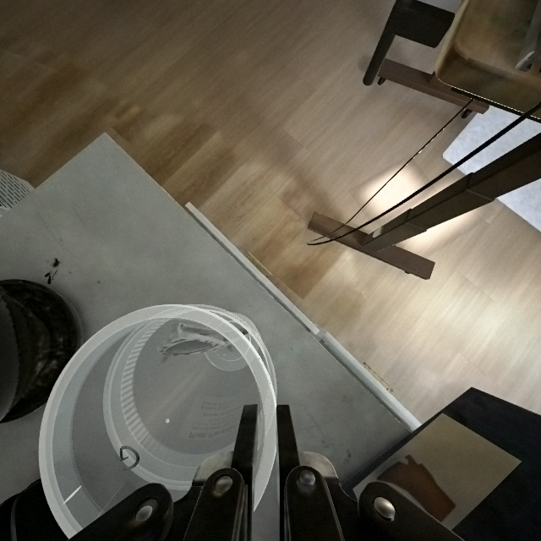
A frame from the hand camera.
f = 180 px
Prompt: Camera-to-spot at pixel <219, 297> range? In meters, please. Leave out the unit.
Response: 0.267

Prompt: Estimate how far the spot at pixel <122, 106> lies from the spot at pixel <450, 452> in the physical scene. In meters, please. Leave out the unit.
Response: 1.674

Prompt: Work out how far the spot at pixel <7, 141> is from the camera's viewpoint. In meters, please. Leave out the unit.
Response: 0.960

Prompt: how far is it the spot at pixel <219, 297> to the spot at pixel <39, 66>
In meters, please. Leave out the unit.
Response: 1.842

Prompt: From the spot at pixel <19, 148>, how far is the spot at pixel <53, 255>? In meters, please. Leave out the unit.
Response: 1.351

Prompt: As seen in the photo, which lies farther from the camera: the spot at pixel <19, 148> or the spot at pixel <53, 255>?
Response: spot at pixel <19, 148>

